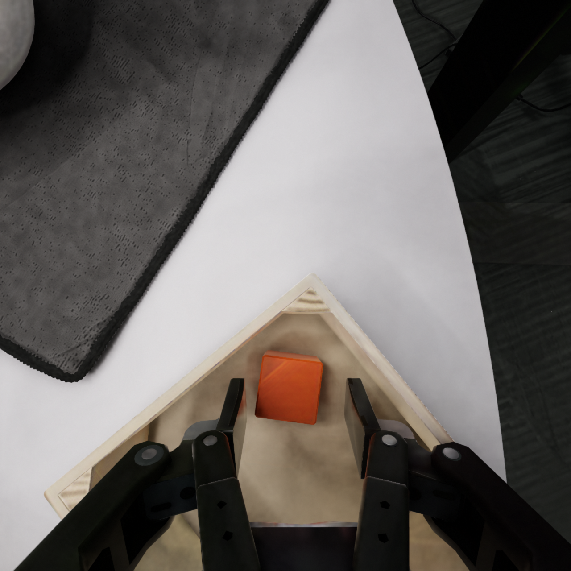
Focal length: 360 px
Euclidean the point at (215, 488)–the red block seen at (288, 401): 7.1 centimetres
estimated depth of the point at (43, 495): 19.4 centimetres
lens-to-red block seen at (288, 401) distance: 16.6 centimetres
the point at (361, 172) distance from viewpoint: 21.0 centimetres
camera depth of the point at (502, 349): 93.1 centimetres
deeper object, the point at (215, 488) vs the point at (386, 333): The point at (386, 333)
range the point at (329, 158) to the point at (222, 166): 6.2 centimetres
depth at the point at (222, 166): 20.7 centimetres
